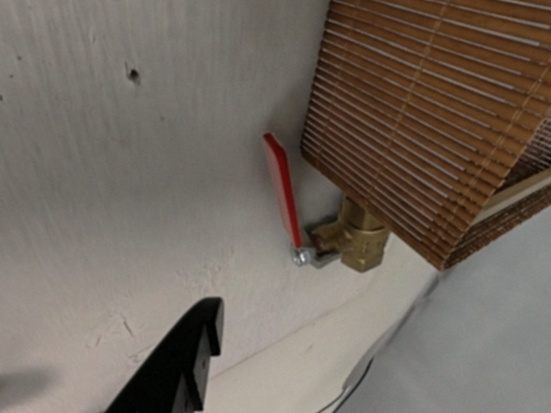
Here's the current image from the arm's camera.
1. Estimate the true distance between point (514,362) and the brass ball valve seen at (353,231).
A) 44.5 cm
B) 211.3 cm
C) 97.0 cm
A)
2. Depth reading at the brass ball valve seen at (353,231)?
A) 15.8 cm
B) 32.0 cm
A)
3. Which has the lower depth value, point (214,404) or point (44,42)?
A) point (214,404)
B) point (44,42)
B)
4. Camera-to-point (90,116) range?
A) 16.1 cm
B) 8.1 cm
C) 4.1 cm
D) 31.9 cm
B)
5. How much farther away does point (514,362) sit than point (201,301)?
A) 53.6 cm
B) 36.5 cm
B)
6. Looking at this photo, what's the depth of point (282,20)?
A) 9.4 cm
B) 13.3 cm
A)
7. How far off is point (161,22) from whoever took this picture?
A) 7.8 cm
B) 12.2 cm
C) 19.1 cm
A)
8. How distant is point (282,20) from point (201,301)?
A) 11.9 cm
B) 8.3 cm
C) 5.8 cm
B)
